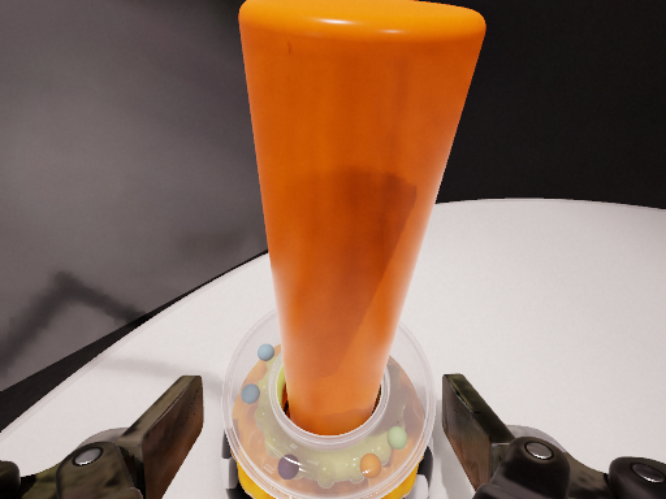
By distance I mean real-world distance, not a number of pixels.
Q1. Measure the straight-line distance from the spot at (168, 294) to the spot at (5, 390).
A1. 0.68 m or so.

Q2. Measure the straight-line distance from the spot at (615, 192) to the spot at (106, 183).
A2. 1.60 m or so.

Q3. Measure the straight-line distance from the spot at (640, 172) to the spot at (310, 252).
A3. 0.99 m or so.

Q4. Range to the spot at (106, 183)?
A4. Approximately 1.22 m.

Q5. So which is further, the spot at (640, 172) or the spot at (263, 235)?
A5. Probably the spot at (263, 235).

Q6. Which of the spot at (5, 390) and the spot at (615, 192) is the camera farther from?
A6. It's the spot at (5, 390).

